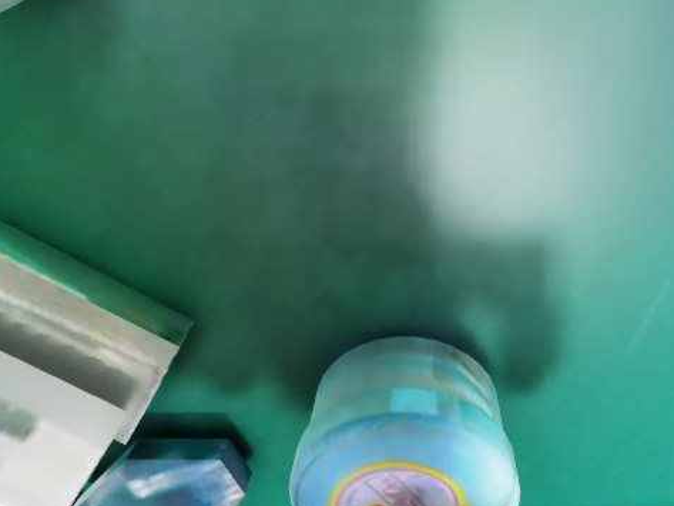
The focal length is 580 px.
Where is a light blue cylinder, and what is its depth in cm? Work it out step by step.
Position in the image: (403, 445)
Edges: (296, 454), (512, 454)
Span in the image = 512 − 296 = 216 px
True span ≈ 4.8 cm
Depth = focal length × true span / span in the image = 580 × 4.8 / 216 = 12.9 cm
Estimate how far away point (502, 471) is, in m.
0.13
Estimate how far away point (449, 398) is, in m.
0.13
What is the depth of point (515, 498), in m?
0.13
